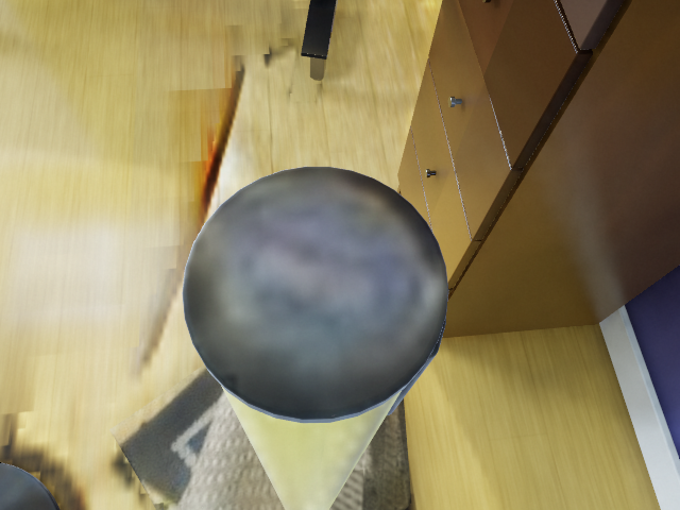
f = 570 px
How far from the surface at x=537, y=100 is the surface at x=541, y=198 in centimeters?
Answer: Around 16 cm.
What distance separates the surface at x=206, y=206 from the surface at x=519, y=91 in centimeters?
Answer: Somewhere around 86 cm.
Depth of the surface at x=255, y=28 from the viewer in centimeters?
Answer: 158 cm from the camera.
Estimate how far from the lens the surface at x=44, y=361 is. Measure in centimeters.
Answer: Roughly 114 cm.
Camera-to-surface at x=504, y=350 range in centimeters?
Answer: That's 121 cm.
distance from camera to the surface at x=541, y=198 in centimeters?
Answer: The depth is 71 cm.
If I'm looking through this camera, how far away is the surface at x=206, y=206 in centimeters?
Answer: 132 cm or so.
Depth to the surface at x=537, y=100, please. Measure in centimeters.
Answer: The depth is 58 cm.
